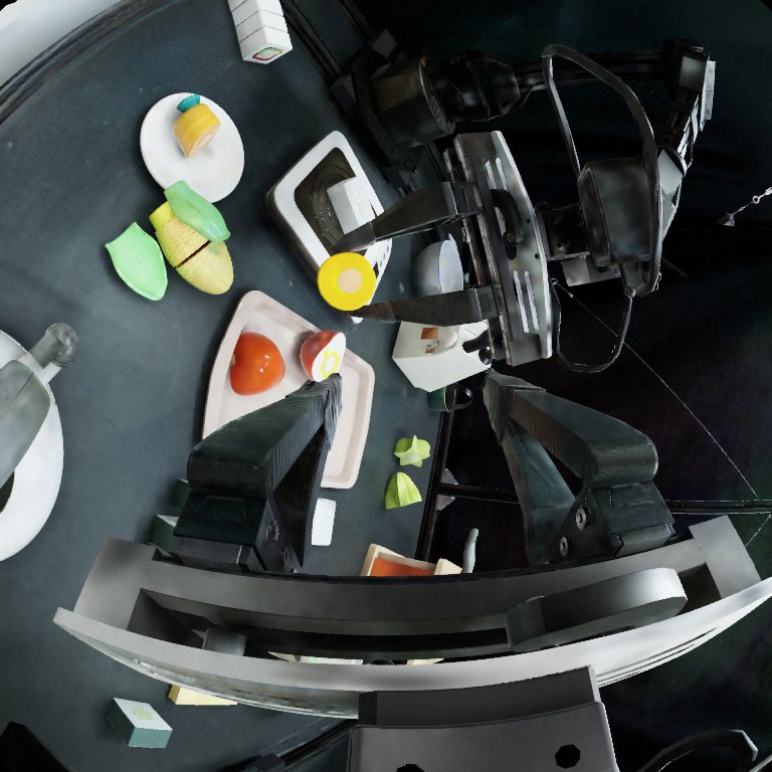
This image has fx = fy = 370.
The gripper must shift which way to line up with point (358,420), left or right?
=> left
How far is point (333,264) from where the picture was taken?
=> 201 millimeters
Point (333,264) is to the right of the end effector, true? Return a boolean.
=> false
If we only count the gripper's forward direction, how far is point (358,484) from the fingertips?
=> 167 millimeters
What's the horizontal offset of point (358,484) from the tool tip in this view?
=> left by 46 millimeters
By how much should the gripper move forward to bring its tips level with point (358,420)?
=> 203 millimeters
